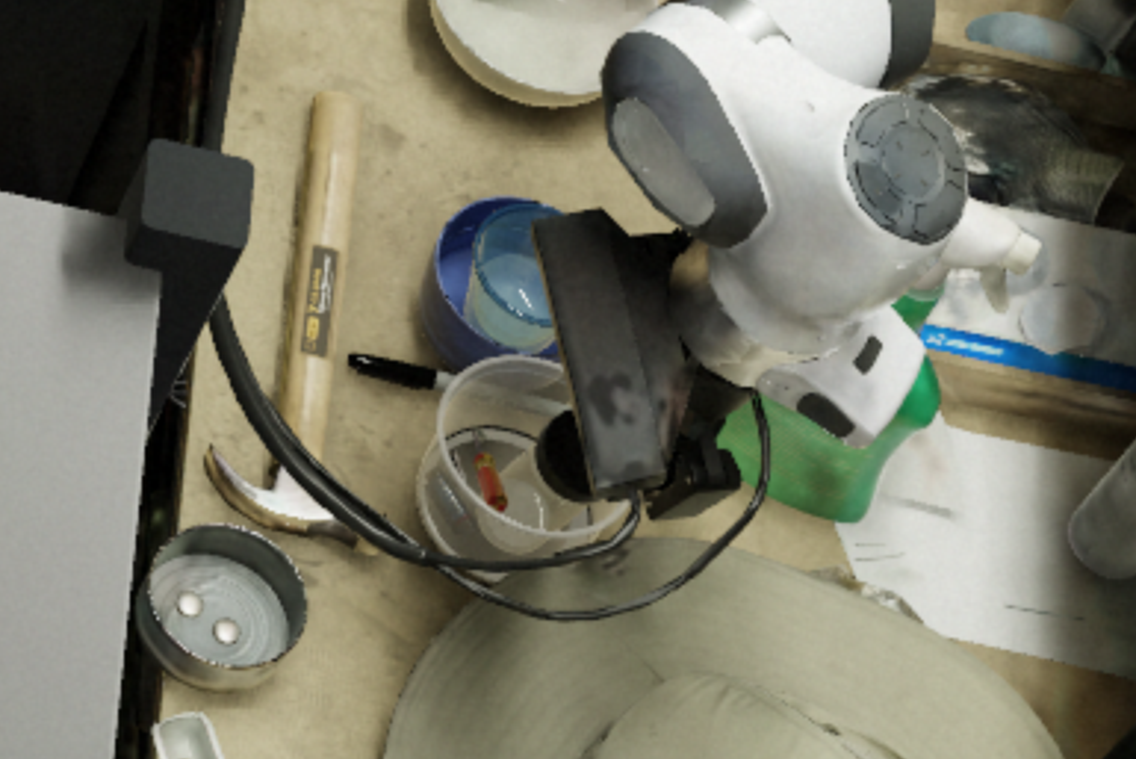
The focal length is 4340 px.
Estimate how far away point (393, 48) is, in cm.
255.5
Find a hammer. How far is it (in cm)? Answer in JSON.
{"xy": [326, 287], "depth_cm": 241.4}
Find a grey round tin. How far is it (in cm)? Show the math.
Pixel: (267, 600)
Opposite edges: (183, 685), (258, 535)
Apparent size = √((258 − 183)² + (685 − 535)²) = 168 px
Real size ≈ 9.1 cm
Depth = focal length × real size ÷ apparent size = 4340 × 9.1 ÷ 168 = 235.1 cm
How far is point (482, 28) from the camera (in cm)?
257.8
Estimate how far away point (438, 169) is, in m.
2.517
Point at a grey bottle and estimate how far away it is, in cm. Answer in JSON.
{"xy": [1128, 512], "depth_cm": 246.8}
